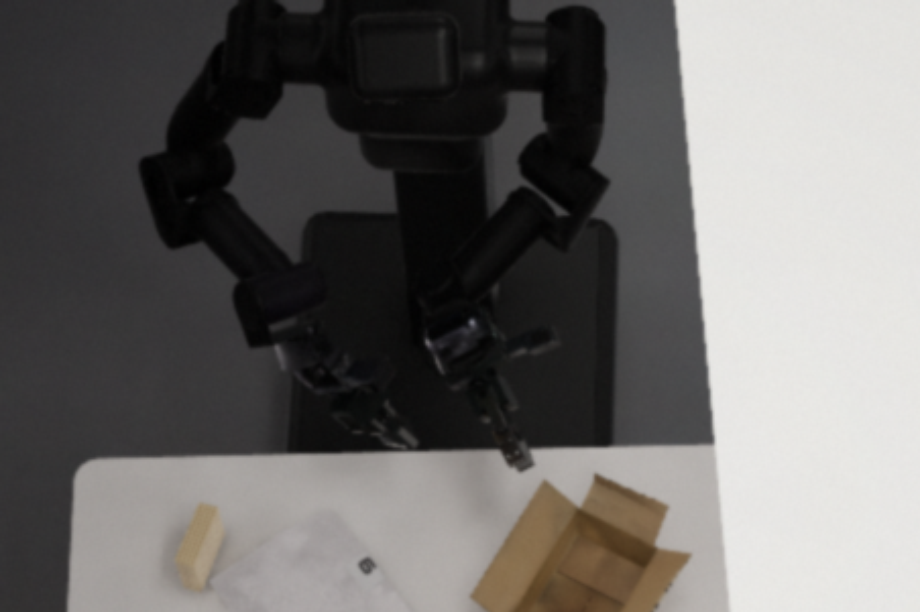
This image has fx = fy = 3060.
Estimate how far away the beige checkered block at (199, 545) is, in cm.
478.3
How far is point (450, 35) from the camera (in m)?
4.103
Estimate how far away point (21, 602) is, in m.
5.439
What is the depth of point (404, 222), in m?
5.018
